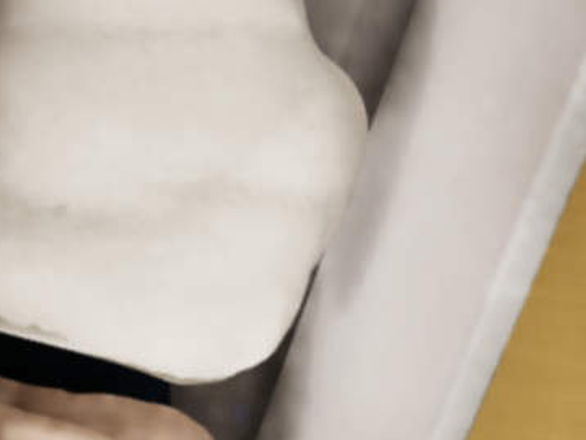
Operator: does pixel <495, 383> sit closer to the lens than pixel <222, 134> does
(Y/N)
Robot: N.
Operator: Can you tell how far pixel <258, 388> is from the camera in inches?
Robot: I'd estimate 15.2 inches.
Operator: Which is nearest the camera out of pixel <316, 13> and pixel <204, 121>?
Robot: I'd say pixel <204, 121>.
Operator: I need to know: is pixel <150, 404> over 18 inches from the camera? (Y/N)
Robot: N.
Operator: Camera distance of pixel <303, 129> in inches?
Robot: Roughly 11.7 inches from the viewpoint.
